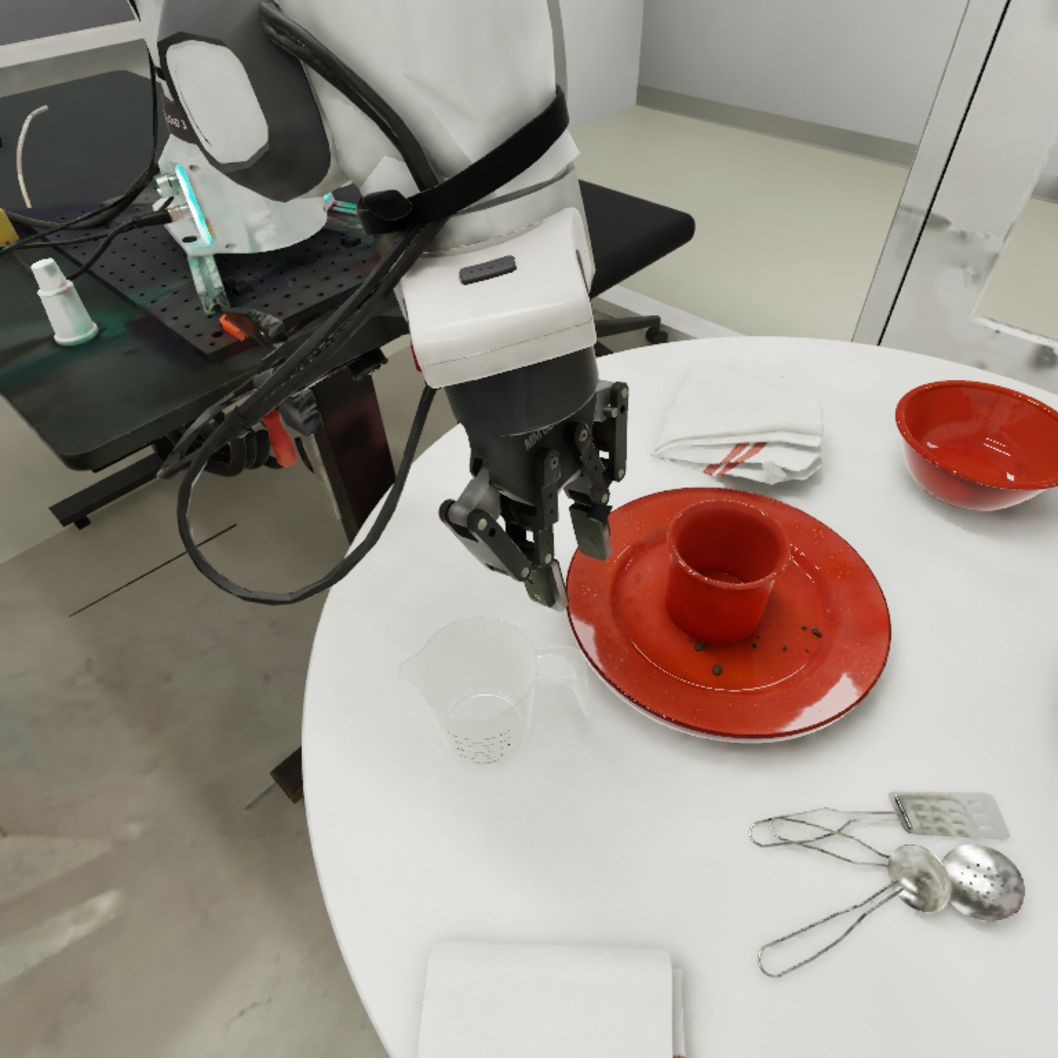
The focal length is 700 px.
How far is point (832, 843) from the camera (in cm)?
47.4
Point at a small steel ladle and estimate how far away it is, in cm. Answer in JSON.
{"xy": [908, 874], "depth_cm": 45.3}
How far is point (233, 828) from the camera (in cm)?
122.3
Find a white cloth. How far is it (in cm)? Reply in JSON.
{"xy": [725, 423], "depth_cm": 73.1}
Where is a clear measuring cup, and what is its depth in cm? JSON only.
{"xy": [485, 708], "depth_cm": 55.0}
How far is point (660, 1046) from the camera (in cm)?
37.8
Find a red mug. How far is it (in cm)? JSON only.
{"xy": [741, 540], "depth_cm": 58.2}
